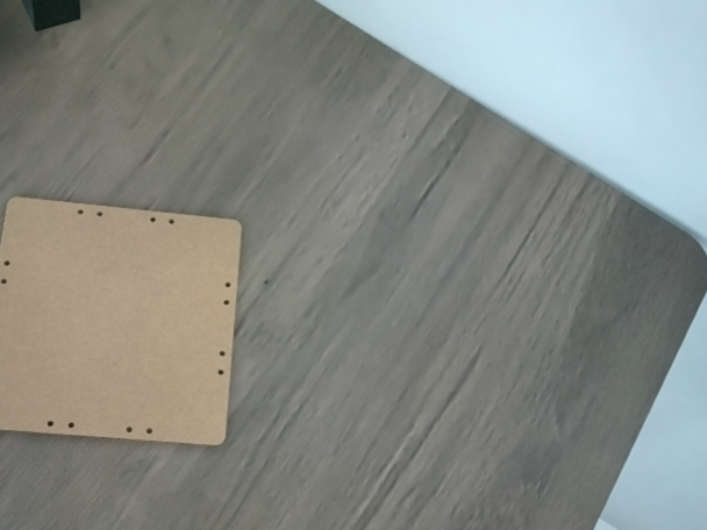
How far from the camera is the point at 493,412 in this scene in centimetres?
62.6

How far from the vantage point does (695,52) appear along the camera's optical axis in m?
0.580

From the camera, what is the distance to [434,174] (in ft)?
2.231

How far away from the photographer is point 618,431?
2.094ft

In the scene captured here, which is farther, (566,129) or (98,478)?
(566,129)

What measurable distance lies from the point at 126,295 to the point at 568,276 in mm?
298

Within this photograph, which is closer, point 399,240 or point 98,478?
point 98,478

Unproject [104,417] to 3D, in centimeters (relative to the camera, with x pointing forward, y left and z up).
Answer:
(57.4, 14.9, -9.1)

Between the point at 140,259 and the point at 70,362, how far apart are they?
7.8 cm

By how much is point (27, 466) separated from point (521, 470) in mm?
302

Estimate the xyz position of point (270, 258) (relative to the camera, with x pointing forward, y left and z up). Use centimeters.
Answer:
(63.4, 5.4, 0.4)

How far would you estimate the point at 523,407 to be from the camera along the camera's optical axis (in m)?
0.631

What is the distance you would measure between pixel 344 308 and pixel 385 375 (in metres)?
0.051

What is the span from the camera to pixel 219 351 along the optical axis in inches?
23.69

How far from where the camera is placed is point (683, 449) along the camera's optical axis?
1.014m

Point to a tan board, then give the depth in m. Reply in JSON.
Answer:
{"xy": [98, 285], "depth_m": 0.602}

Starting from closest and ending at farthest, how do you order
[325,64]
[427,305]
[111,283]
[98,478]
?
[98,478] → [111,283] → [427,305] → [325,64]

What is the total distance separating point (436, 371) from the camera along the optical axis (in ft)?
2.062
